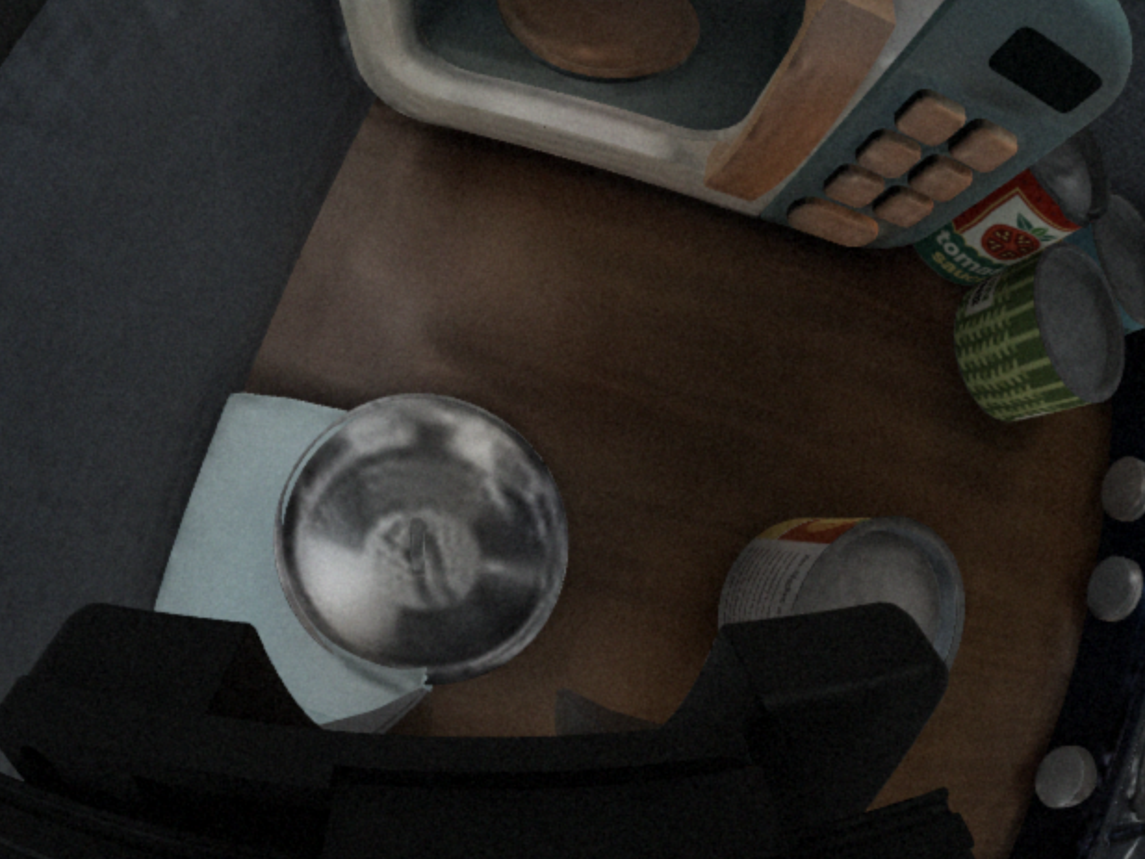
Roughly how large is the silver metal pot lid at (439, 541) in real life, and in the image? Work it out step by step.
Physical span ≈ 9.4 cm
Edges: (284, 488), (562, 583)
Span in the image = √((562 − 284)² + (583 − 488)²) = 294 px
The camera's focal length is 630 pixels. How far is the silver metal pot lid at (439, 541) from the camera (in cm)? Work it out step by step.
Distance = focal length × physical span / span in the image = 630 × 9.4 / 294 = 20.1 cm
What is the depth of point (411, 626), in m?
0.184
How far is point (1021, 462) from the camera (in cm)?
20.6
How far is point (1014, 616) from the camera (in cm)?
19.2
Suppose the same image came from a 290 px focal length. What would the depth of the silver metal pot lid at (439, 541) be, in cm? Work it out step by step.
Distance = focal length × physical span / span in the image = 290 × 9.4 / 294 = 9.3 cm
